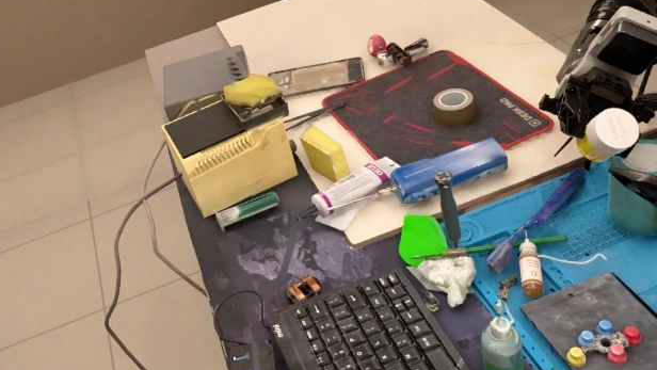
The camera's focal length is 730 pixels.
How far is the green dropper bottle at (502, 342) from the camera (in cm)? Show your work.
True size ≈ 3.2 cm
Edges: (482, 345), (521, 341)
Size in the image = √((521 - 482)² + (345 - 341)²) = 39 px
Depth = focal length · true size / size in the image = 730 · 3.2 / 39 = 59.9 cm
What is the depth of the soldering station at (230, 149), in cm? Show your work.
True size ≈ 14.2 cm
Edges: (181, 172), (284, 125)
Size in the image = √((284 - 181)² + (172 - 125)²) = 113 px
Depth = focal length · true size / size in the image = 730 · 14.2 / 113 = 91.7 cm
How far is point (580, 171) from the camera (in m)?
0.806
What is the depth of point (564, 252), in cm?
73.1
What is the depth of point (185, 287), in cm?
188.4
